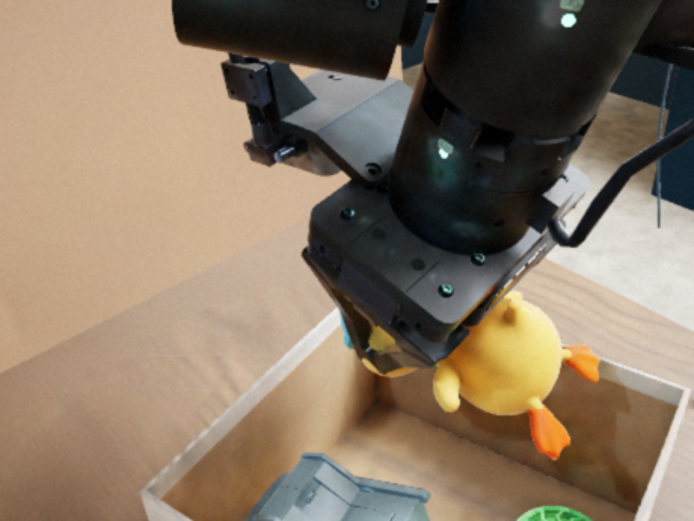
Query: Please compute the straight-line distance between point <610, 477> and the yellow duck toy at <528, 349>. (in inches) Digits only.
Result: 6.2
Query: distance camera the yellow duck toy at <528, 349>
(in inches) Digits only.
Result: 11.4
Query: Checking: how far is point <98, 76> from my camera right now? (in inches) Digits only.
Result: 19.4
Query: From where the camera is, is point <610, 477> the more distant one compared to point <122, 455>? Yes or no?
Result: no
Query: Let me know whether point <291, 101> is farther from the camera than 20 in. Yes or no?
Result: no
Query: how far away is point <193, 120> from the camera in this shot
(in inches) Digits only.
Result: 22.0
